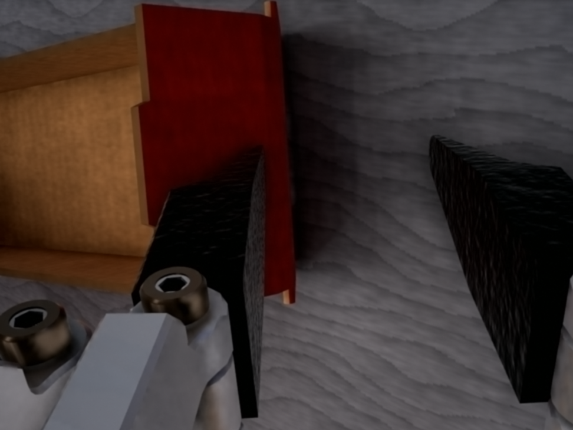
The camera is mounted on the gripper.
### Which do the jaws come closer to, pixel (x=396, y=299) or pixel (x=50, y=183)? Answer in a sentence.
Of pixel (x=396, y=299) and pixel (x=50, y=183), the manipulator's fingertips sit nearer to pixel (x=396, y=299).

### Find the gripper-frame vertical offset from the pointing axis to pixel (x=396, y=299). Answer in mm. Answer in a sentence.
The TCP, moving up or down in the end effector's frame to center on pixel (x=396, y=299), needs to go 41 millimetres down.

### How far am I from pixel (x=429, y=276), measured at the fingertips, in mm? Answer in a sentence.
The separation between the fingertips and pixel (x=429, y=276) measures 39 millimetres.

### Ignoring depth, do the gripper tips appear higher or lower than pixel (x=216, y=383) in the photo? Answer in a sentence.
In the photo, the gripper tips appear higher than pixel (x=216, y=383).

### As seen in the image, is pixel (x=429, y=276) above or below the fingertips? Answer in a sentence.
Pixel (x=429, y=276) appears below the fingertips in the image.

